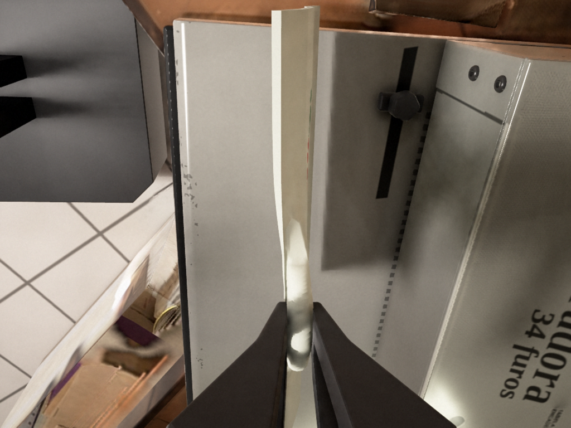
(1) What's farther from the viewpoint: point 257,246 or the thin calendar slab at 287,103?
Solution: point 257,246
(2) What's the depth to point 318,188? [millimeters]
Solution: about 306 mm
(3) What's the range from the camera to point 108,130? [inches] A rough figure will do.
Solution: about 41 in
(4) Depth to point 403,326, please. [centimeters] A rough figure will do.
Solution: about 32 cm
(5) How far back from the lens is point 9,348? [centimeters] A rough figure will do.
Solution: about 165 cm
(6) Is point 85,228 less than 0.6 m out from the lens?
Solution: no
